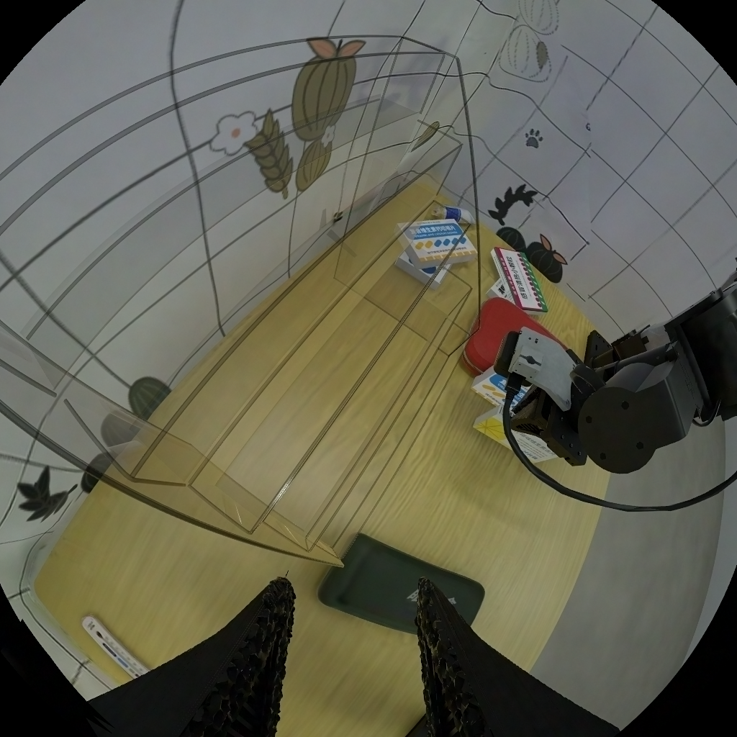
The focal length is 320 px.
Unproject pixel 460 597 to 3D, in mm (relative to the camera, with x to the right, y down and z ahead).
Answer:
(104, 260, 290)

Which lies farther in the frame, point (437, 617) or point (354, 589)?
point (354, 589)

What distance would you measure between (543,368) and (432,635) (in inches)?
9.42

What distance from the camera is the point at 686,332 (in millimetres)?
144

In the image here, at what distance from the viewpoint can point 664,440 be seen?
0.118 meters

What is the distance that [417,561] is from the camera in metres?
0.305

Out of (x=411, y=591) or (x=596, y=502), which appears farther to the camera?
(x=411, y=591)

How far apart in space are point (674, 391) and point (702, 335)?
6.7 centimetres

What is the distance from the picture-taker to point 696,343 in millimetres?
137

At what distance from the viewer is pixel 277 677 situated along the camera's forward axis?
0.194 ft

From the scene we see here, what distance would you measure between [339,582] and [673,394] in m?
0.323

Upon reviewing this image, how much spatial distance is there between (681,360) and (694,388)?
24 millimetres

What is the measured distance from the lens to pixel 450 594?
0.289 m

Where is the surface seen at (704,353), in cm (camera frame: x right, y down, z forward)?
(22.7, -1.0, 13.0)

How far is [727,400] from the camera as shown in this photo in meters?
0.115

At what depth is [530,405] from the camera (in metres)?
0.285

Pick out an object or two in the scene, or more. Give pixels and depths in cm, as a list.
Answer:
- clear tiered acrylic rack (237, 207): 11.8 cm

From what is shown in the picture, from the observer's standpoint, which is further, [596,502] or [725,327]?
[596,502]
